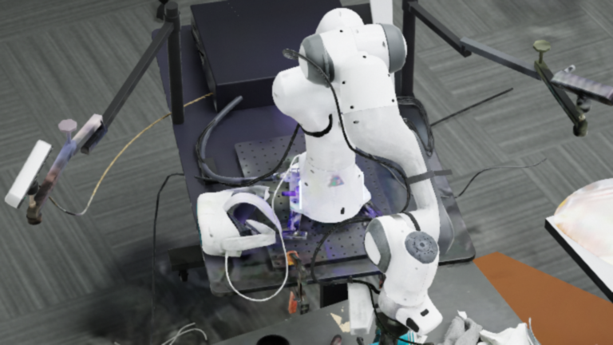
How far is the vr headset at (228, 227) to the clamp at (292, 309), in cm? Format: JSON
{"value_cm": 27}
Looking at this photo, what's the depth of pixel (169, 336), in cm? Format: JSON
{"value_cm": 537}
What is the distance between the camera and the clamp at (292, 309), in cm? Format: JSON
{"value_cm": 457}
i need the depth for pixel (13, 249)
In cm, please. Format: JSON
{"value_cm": 564}
